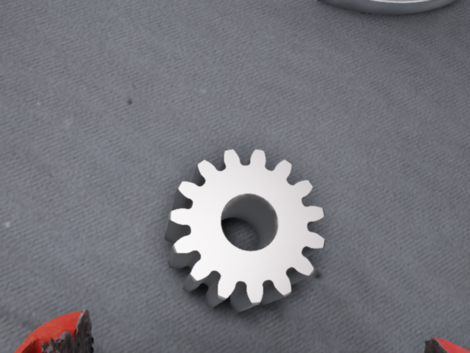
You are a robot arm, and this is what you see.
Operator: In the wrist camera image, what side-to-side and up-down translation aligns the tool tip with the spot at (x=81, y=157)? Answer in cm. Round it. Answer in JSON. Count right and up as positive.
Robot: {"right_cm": -5, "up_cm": 2}
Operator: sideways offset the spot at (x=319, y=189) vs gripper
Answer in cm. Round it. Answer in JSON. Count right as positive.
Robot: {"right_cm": 2}
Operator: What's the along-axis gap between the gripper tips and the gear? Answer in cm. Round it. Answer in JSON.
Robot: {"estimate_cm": 5}
